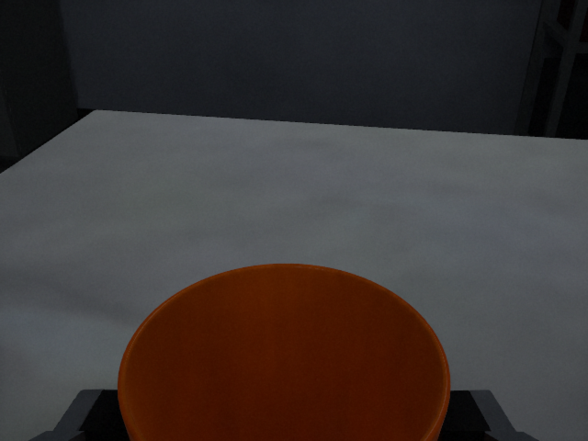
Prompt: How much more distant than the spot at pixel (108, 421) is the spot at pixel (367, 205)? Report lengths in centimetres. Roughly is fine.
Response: around 26 cm

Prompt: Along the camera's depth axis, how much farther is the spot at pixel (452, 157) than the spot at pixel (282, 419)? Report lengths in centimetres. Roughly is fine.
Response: around 28 cm

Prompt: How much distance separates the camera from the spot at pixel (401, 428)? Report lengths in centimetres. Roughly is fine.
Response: around 13 cm

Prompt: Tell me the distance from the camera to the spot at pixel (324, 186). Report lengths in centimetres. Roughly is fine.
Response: around 39 cm

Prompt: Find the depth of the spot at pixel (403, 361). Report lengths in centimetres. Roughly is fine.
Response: around 13 cm

